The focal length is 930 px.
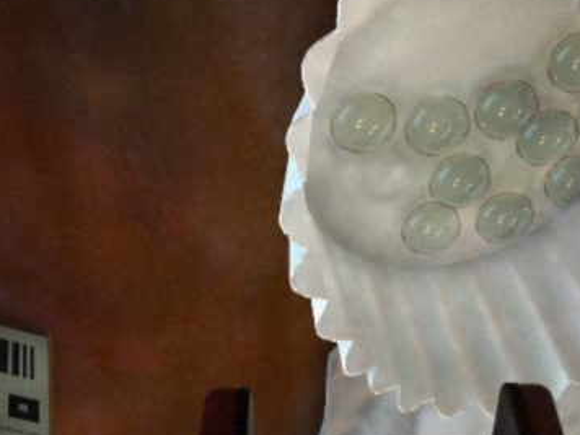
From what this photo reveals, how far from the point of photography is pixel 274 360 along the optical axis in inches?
12.13

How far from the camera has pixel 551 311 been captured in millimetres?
281

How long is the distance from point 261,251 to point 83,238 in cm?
5.2

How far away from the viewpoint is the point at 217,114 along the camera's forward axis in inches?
9.57

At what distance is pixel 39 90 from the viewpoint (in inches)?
9.01

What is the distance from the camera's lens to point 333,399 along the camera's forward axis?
0.32 m

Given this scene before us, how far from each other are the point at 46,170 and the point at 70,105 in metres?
0.02

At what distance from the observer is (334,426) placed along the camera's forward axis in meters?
0.32

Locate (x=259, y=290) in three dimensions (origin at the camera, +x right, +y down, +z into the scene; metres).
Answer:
(-0.009, 0.023, 0.286)

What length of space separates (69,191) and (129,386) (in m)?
0.08

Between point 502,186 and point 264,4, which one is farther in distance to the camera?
point 502,186

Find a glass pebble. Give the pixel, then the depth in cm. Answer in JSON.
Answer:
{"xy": [562, 189], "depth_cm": 26.9}

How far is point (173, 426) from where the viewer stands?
0.32m

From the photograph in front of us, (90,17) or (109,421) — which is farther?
(109,421)

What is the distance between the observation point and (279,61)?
23.7 cm

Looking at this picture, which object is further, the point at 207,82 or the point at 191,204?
the point at 191,204

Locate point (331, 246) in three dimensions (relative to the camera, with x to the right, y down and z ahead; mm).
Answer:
(12, 8, 270)

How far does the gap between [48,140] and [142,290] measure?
2.33 inches
